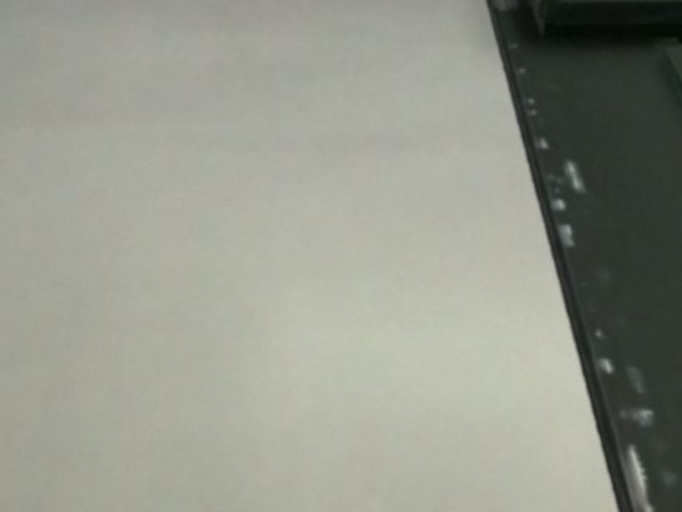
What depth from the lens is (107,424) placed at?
20.8cm

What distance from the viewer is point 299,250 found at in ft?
0.833

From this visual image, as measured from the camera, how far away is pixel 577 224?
0.258 metres

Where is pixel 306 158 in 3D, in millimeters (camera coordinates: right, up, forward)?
(-12, 35, 287)

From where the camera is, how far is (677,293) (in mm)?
235

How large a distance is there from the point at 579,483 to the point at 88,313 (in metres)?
0.148

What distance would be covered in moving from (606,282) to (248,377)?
0.368 feet

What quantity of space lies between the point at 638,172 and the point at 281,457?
0.538 feet

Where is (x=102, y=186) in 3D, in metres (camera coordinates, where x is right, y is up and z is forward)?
(-0.084, 0.024, 0.278)

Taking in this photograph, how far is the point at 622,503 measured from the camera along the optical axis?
0.189m

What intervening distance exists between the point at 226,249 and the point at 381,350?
0.213ft

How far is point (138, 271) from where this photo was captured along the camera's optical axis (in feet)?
0.815

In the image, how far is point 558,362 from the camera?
0.721 feet

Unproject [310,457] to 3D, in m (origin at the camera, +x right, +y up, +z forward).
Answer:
(-0.008, -0.052, 0.200)

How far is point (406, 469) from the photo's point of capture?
197mm

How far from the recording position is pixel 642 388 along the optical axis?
0.211 m
